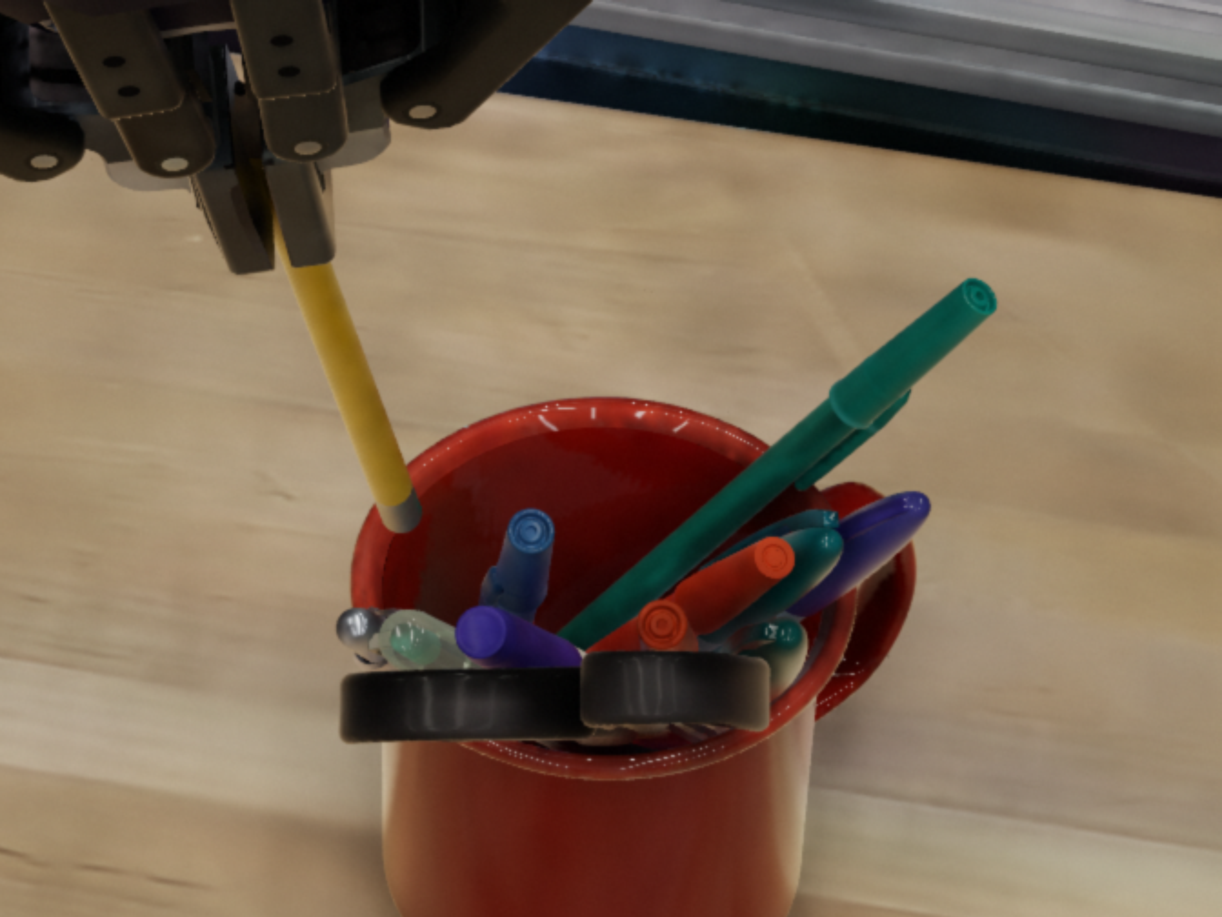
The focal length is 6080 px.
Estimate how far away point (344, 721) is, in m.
1.00
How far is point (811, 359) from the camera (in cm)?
124.1
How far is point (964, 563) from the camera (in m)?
1.20
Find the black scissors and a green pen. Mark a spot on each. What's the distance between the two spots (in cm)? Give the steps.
Black scissors: pixel (630, 681), depth ~ 97.3 cm
Green pen: pixel (604, 617), depth ~ 113.6 cm
Difference across the image ~ 1.0 cm
Depth difference = 113.6 - 97.3 = 16.3 cm
Straight-line distance = sqrt(difference across the image**2 + depth difference**2) = sqrt(1.0**2 + 16.3**2) = 16.3 cm
